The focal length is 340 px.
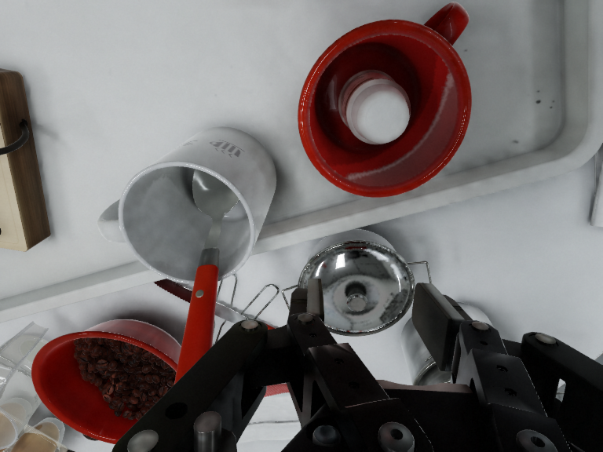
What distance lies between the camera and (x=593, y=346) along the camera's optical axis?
35.2cm

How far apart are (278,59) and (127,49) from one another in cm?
11.0

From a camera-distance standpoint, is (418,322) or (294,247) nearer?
(418,322)

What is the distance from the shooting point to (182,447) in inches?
2.78

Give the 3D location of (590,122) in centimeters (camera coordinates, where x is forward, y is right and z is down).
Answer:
(23.2, 19.4, -6.9)

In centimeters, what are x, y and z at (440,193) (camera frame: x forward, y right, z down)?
(25.9, 10.5, -2.4)

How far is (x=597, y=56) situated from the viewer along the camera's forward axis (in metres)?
0.214

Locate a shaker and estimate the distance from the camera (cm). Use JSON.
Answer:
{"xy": [389, 111], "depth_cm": 18.9}

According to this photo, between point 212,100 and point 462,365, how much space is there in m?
0.239

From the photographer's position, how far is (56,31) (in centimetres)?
24.7

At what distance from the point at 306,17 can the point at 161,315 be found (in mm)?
310

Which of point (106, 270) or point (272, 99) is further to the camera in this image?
point (106, 270)

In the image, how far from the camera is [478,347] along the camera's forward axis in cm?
10.7

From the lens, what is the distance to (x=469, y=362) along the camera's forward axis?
0.098 metres

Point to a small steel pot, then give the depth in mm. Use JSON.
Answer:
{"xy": [356, 233], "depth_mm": 296}

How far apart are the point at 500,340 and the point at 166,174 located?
0.225 meters

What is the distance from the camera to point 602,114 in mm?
228

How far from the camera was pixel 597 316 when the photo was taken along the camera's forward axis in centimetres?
33.5

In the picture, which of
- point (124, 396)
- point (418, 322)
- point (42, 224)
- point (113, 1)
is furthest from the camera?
point (124, 396)

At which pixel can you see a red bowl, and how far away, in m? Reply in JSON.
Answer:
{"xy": [89, 420], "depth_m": 0.375}

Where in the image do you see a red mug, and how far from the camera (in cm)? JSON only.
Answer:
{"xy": [421, 55], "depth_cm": 20.2}
